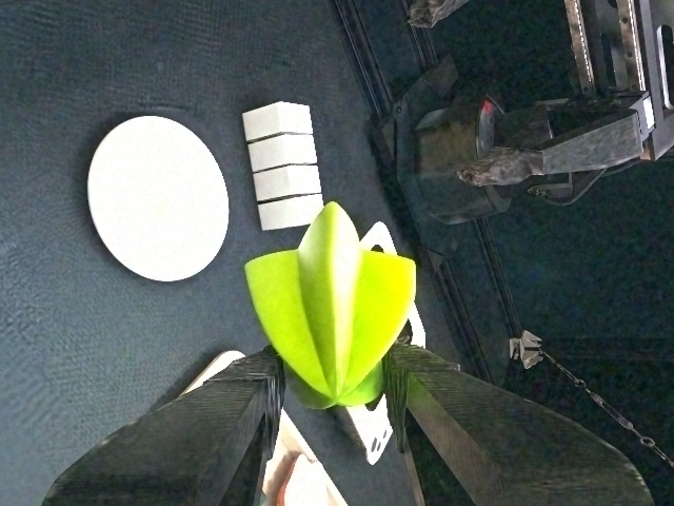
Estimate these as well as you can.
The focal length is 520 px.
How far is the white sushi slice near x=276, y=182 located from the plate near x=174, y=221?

approximately 86 millimeters

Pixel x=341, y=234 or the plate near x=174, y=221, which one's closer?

pixel x=341, y=234

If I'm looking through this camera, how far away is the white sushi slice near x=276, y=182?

approximately 384 millimeters

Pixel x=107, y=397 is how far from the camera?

approximately 287 millimeters

